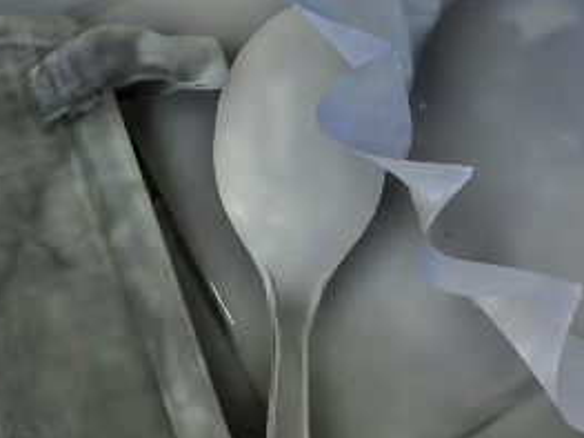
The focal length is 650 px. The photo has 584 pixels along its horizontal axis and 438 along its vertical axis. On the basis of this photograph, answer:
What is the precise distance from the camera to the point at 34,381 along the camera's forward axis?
0.105m

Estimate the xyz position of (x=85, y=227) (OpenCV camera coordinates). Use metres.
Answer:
(-0.036, 0.001, 0.109)

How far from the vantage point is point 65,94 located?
10.8 centimetres

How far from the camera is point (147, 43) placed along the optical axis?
113 mm

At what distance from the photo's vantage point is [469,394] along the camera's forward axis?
122 mm

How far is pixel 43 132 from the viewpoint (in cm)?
11.1

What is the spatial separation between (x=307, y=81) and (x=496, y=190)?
0.043 m

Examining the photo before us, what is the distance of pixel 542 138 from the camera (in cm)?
12.8

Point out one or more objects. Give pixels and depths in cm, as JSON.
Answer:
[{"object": "spoon", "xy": [274, 172], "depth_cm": 11.2}]

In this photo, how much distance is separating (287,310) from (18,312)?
0.049m

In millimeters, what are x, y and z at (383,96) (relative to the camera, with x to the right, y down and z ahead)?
(11, -15, 77)

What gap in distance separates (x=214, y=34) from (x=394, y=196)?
48mm

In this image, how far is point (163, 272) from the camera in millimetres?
111

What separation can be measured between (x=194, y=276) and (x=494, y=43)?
0.078m

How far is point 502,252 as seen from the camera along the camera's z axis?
12.4cm
